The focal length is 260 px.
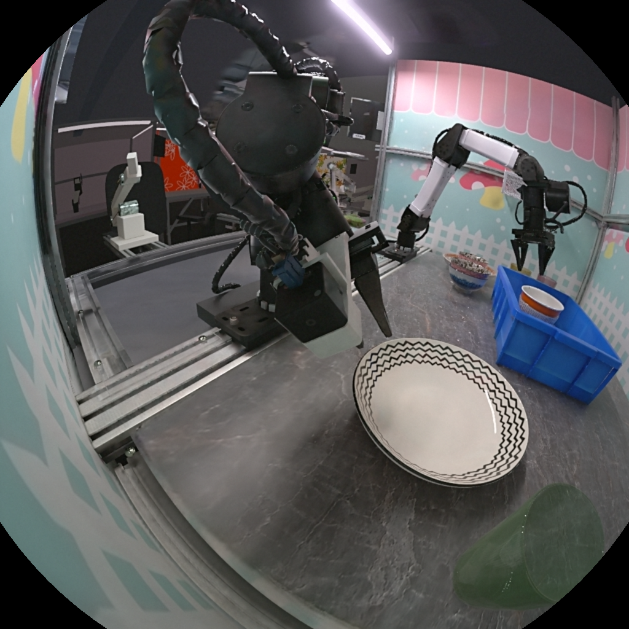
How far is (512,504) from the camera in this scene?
14.8 cm

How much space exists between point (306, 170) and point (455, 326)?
1.395 feet

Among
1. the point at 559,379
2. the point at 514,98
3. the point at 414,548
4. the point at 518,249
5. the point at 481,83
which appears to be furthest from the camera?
the point at 481,83

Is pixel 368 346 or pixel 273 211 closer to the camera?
pixel 273 211

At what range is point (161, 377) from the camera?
0.886 feet

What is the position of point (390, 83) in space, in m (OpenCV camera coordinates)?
(0.347, -1.054, 0.819)

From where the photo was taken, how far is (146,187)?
1375 mm

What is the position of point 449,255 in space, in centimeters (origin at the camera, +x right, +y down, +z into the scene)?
(49.3, -21.4, 84.2)

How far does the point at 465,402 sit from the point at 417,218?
2.055 feet

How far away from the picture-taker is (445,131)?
0.59 metres

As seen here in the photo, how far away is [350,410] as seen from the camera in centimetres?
26.0

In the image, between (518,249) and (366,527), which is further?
(518,249)

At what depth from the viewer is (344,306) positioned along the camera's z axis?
14.5cm

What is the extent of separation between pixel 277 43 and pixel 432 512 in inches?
12.65

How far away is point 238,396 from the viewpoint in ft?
0.86

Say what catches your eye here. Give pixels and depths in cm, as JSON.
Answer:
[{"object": "white shallow bowl", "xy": [403, 392], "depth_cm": 27.8}, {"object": "green cup", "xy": [484, 551], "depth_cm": 8.5}, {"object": "blue plastic bin", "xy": [539, 357], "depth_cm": 29.1}]

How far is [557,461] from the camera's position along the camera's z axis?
6.96 inches

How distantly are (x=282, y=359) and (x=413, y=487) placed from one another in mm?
213
